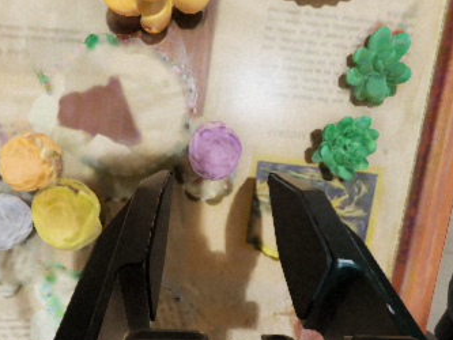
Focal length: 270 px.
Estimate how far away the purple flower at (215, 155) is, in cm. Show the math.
Actual size ≈ 2.7 cm
Endpoints: (215, 121), (215, 180)
Size in the image = 180 - 121 = 59 px
Distance from the camera = focal length * actual size / size in the image = 270 * 2.7 / 59 = 12.4 cm
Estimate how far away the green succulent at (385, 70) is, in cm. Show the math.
Actual size ≈ 2.5 cm
Endpoints: (361, 46), (399, 84)
Size in the image = sqrt((399 - 361)^2 + (84 - 46)^2) = 54 px
Distance from the camera = focal length * actual size / size in the image = 270 * 2.5 / 54 = 12.5 cm
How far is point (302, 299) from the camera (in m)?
0.072
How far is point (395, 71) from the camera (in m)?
0.120
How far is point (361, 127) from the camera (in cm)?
12.2
